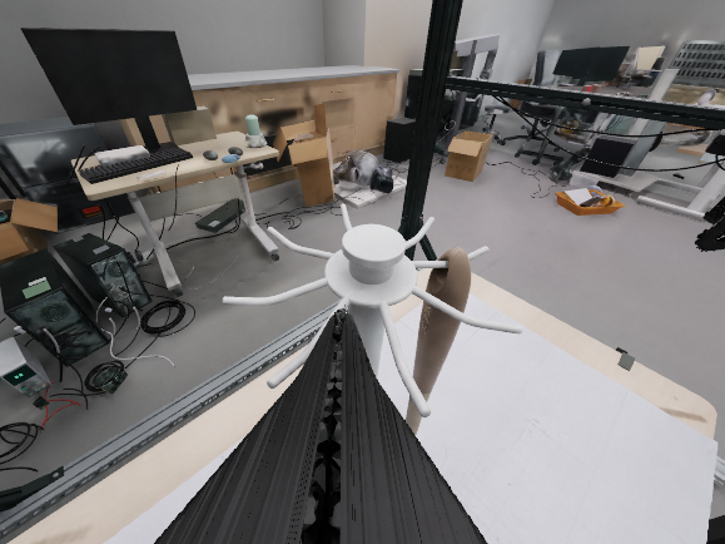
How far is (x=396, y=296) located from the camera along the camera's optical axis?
111 millimetres

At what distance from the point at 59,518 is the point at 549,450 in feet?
2.294

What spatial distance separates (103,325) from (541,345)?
1812 mm

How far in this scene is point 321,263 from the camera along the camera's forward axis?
181.7 centimetres

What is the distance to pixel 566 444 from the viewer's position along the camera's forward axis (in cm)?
46.8

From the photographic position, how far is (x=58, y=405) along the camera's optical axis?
1.090 m

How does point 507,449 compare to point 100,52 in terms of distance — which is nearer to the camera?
point 507,449

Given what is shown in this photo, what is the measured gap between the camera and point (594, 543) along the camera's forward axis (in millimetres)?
379

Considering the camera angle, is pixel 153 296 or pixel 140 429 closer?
pixel 140 429

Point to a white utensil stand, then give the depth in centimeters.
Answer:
[370,260], 10.3 centimeters

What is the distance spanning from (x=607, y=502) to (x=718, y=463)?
1105 mm

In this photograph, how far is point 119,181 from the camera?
1202 millimetres

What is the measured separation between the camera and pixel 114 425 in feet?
3.438

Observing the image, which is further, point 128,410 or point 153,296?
point 153,296

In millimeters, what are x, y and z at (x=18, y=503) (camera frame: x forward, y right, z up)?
(835, -1014, -680)

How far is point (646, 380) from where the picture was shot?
58.2cm

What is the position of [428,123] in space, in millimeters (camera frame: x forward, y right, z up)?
(1251, 283, 639)

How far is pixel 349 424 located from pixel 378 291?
66 millimetres
